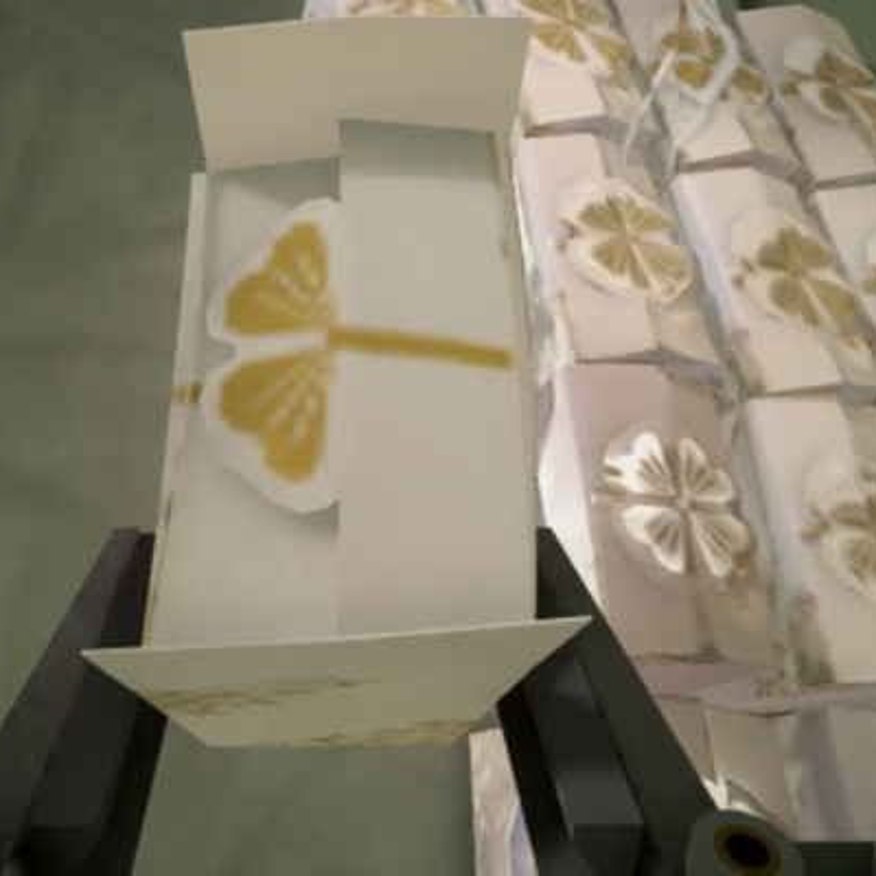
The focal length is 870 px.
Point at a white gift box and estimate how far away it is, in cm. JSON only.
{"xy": [292, 342], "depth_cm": 12.3}
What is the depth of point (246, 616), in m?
0.112
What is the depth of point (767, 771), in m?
0.220
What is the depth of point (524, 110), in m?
0.304
